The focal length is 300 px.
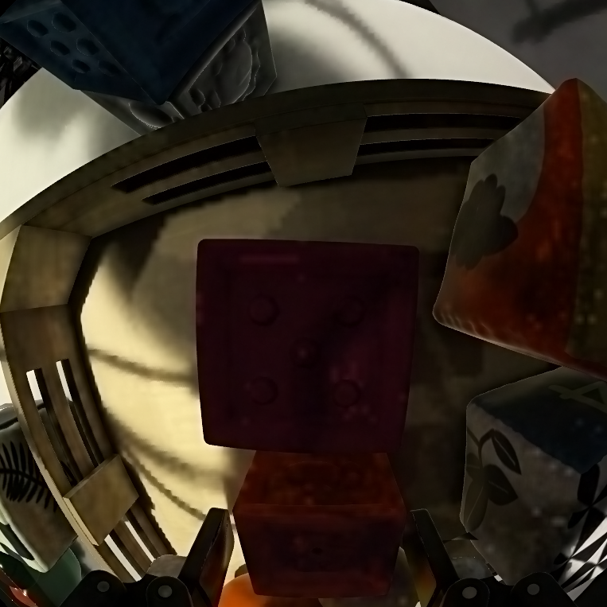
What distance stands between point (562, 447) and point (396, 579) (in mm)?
96

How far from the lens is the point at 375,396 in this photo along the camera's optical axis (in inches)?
2.85

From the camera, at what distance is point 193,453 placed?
0.130 metres

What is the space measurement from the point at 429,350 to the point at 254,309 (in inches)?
3.31

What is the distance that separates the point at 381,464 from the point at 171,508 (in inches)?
5.01

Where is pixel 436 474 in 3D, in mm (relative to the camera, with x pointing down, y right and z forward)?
(87, 66, 124)

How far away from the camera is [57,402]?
105mm

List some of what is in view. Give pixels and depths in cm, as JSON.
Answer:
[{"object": "orange soft cube", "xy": [285, 531], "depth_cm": 7.8}, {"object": "dark magenta cube", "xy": [342, 356], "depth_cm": 7.3}]

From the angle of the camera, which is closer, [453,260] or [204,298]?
[204,298]

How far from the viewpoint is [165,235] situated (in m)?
0.123

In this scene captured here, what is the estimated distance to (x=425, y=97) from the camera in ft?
0.217

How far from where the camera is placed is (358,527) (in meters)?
0.076

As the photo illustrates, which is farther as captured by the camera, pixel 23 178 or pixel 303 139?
pixel 23 178

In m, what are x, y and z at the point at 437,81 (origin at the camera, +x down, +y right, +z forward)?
(-0.066, 0.038, 0.065)

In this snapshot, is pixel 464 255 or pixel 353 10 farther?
pixel 353 10

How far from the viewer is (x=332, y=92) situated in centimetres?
6.8

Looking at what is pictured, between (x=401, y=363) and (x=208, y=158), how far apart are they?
0.087 metres

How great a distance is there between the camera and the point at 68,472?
11.4 cm
